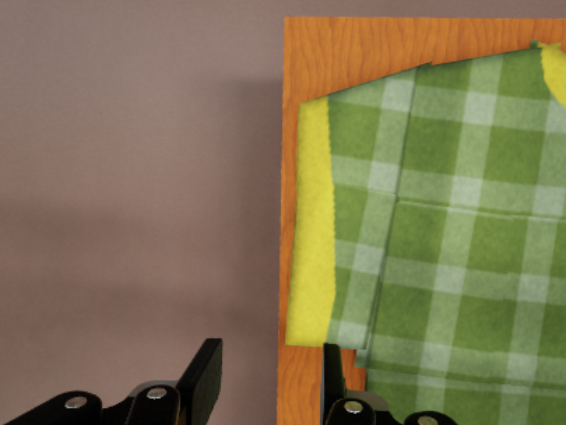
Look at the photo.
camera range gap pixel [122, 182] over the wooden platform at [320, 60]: 125 mm
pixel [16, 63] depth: 322 mm
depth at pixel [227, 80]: 305 mm
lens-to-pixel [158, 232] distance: 325 mm
